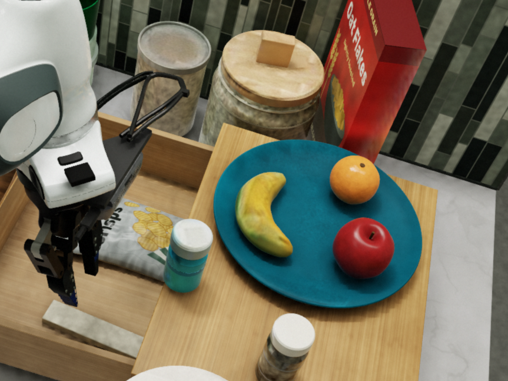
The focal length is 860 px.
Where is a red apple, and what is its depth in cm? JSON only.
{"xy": [365, 245], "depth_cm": 96.5}
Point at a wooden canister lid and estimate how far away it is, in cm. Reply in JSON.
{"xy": [268, 71], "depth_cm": 117.1}
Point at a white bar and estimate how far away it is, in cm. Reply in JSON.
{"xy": [95, 335], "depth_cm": 100.3}
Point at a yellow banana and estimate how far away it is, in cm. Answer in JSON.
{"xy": [272, 243], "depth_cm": 98.4}
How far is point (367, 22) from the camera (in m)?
1.075
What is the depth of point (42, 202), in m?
0.818
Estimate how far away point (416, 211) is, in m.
1.107
